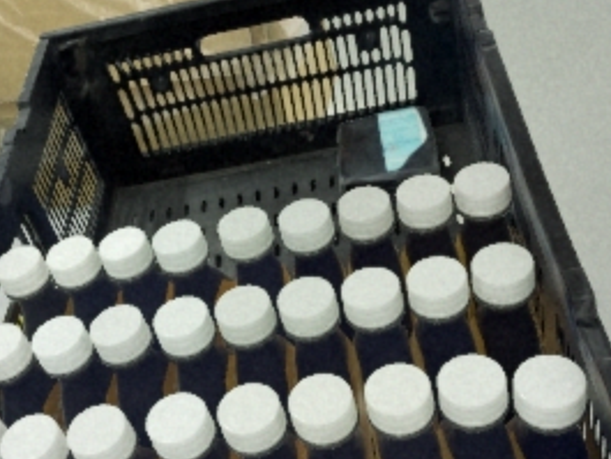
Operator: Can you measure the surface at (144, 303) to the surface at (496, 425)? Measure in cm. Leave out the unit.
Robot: 28.1
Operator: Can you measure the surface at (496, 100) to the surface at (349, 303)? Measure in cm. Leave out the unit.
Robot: 20.0
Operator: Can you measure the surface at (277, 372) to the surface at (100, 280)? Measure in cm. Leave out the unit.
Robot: 16.5
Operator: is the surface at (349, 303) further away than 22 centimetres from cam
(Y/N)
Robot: Y
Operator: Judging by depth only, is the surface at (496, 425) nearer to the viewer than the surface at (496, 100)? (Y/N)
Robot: Y
